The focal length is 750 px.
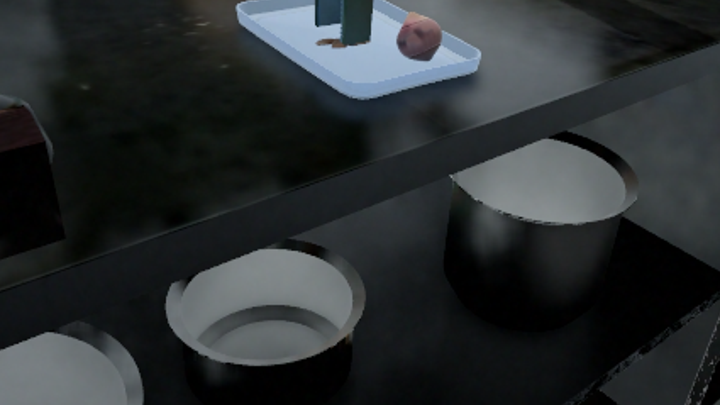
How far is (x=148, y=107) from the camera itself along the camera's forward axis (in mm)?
518

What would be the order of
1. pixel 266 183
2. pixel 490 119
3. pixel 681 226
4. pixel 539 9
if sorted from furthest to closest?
1. pixel 681 226
2. pixel 539 9
3. pixel 490 119
4. pixel 266 183

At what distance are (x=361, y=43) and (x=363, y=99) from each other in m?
0.090

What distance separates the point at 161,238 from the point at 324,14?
286 mm

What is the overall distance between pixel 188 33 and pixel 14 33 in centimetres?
13.1

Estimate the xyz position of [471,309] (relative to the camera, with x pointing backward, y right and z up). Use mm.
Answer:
(-983, 148, -141)

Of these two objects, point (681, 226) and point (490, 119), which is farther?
point (681, 226)

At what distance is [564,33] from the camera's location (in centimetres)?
68.7

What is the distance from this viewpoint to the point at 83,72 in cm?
56.1

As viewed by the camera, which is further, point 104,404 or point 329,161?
point 104,404

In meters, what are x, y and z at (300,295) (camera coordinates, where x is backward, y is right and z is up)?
(-0.955, -0.073, -0.117)

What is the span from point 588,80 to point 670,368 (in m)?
0.805

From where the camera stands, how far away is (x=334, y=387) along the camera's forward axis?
84.0 centimetres

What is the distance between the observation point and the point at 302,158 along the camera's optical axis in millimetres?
470

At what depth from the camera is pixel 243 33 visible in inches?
25.29

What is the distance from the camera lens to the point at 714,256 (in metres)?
1.091

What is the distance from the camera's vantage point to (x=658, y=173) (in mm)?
1127
